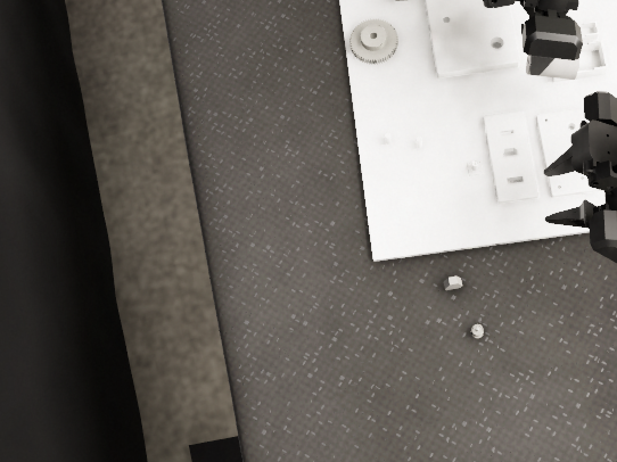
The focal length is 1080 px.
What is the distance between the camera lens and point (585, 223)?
1.138 metres

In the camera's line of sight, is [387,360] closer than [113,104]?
Yes

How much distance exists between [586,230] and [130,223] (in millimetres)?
1177

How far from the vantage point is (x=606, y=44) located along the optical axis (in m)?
1.376

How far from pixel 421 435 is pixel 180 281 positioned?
102.8cm

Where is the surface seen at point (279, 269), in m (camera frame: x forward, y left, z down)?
(1.333, 0.036, 0.047)

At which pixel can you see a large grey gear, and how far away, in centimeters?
(377, 35), 139.5 centimeters

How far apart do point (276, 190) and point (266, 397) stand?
263mm

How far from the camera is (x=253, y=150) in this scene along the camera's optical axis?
139.0 centimetres

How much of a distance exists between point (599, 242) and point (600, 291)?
0.179 meters

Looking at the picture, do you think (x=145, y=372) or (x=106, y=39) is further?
(x=106, y=39)

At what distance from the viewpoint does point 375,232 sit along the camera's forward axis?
1328 millimetres

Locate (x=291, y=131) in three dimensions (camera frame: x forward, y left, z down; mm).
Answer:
(1395, 21, -128)

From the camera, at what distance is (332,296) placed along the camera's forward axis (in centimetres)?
131.4

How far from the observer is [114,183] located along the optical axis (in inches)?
89.64

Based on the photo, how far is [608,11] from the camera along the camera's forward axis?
4.563ft

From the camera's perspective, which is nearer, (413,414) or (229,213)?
(413,414)

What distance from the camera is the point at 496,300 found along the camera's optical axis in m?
1.288
